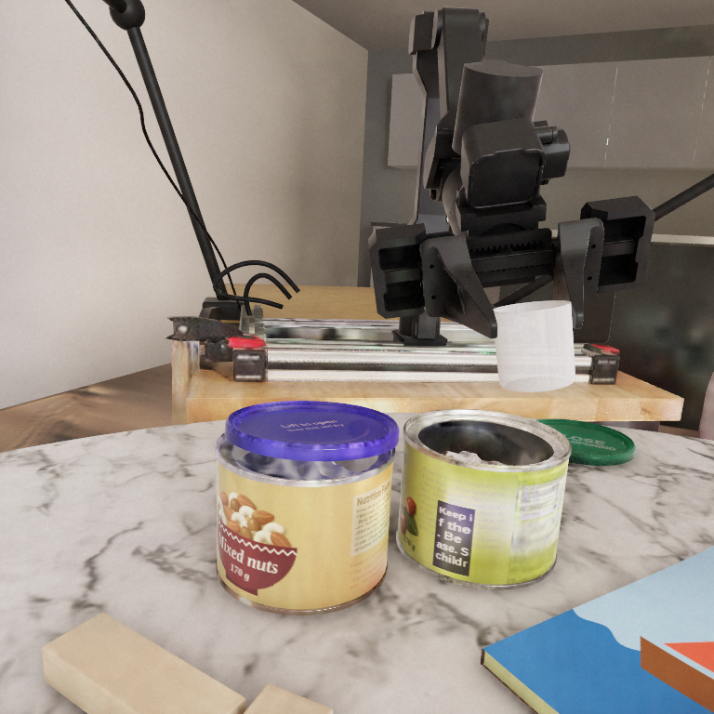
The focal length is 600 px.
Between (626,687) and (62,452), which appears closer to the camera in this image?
(626,687)

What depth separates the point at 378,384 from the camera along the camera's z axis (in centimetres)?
74.1

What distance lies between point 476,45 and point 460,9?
49 millimetres

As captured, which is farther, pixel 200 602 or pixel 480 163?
pixel 480 163

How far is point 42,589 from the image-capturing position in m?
0.272

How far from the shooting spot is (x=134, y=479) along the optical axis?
38.7 centimetres

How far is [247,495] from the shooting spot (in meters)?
0.256

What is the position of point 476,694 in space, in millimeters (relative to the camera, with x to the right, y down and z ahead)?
(44, 125, 223)

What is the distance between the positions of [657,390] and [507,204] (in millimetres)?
505

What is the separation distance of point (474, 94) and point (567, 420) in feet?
0.915

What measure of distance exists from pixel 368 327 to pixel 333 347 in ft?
0.624

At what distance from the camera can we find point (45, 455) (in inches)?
16.47

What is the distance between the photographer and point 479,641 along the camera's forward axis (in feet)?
0.826

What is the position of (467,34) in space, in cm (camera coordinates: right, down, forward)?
(10.9, -32.0, 59.9)

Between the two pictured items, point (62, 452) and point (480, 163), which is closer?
point (480, 163)

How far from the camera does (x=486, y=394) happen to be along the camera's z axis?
2.375 ft

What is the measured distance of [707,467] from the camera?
454mm
